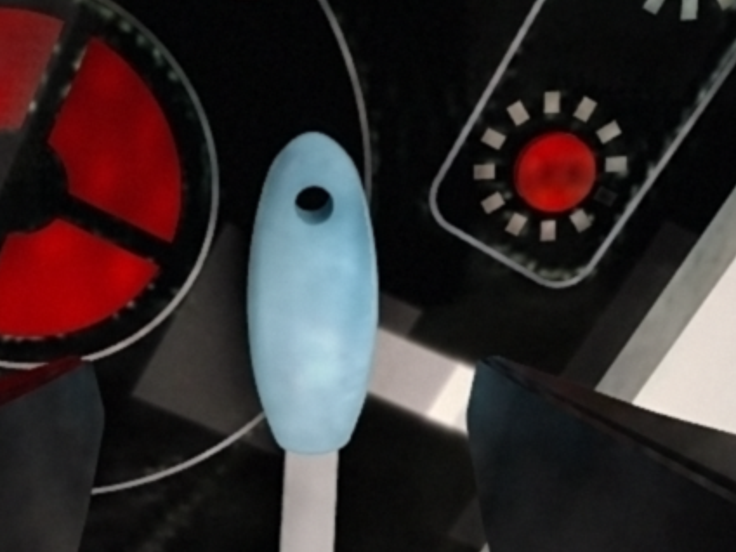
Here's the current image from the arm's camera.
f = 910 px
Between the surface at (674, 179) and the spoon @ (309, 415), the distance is 6.5 cm.
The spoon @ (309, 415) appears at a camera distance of 13.7 cm.
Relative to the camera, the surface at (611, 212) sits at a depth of 14.1 cm.
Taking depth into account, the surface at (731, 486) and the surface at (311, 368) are 8.7 cm apart.
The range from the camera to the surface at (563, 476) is 7.6 cm.
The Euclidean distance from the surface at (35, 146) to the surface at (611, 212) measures 8.7 cm.
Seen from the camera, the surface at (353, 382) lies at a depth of 13.6 cm.
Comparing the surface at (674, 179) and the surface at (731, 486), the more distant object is the surface at (674, 179).
